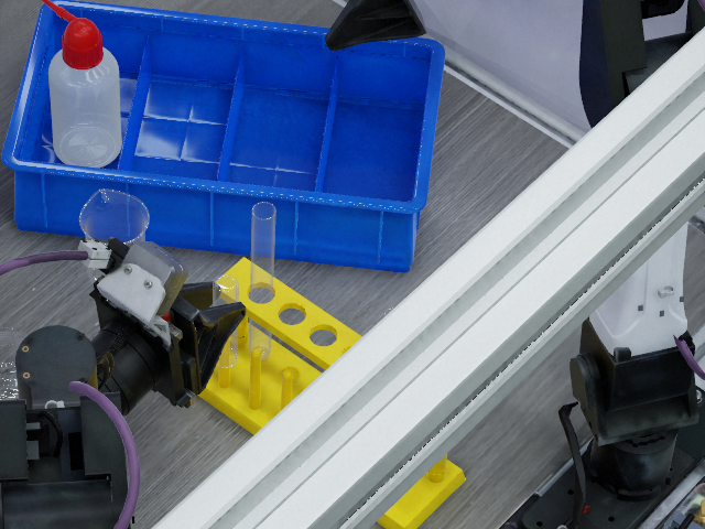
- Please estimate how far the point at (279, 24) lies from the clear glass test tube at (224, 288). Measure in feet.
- 1.1 feet
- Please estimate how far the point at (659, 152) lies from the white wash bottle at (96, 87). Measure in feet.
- 4.2 feet
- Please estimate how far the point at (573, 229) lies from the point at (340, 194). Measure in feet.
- 4.3 feet
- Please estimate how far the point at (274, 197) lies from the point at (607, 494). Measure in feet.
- 1.2 feet
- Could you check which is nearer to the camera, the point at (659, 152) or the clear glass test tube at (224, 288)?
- The point at (659, 152)
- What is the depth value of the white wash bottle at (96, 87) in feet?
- 7.4 feet
